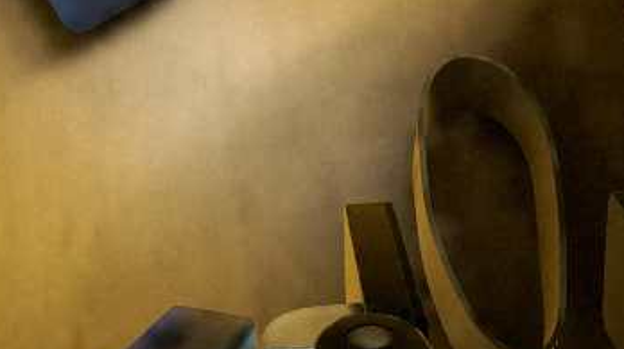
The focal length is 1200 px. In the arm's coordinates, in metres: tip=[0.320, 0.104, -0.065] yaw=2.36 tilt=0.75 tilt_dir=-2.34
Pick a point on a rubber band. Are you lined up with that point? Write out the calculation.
Rubber band: pixel (483, 85)
Where the gripper would land if it went straight down: (469, 319)
Gap right in the image ≈ 0.006 m
Gap up in the image ≈ 0.041 m
Image right, in the arm's axes = (cos(yaw), sin(yaw)) = (cos(2.36), sin(2.36)) = (-0.710, 0.704)
Image up, in the arm's axes = (-sin(yaw), cos(yaw)) = (-0.704, -0.710)
Move = gap right × image right + gap up × image up = 0.006 × (-0.710, 0.704) + 0.041 × (-0.704, -0.710) = (-0.033, -0.025) m
Goal = tip + move = (0.320, 0.104) + (-0.033, -0.025) = (0.287, 0.079) m
Length of the move = √((-0.033)² + (-0.025)²) = 0.041 m
Lined up (within 0.02 m)? 0.041 ≥ 0.02, so no
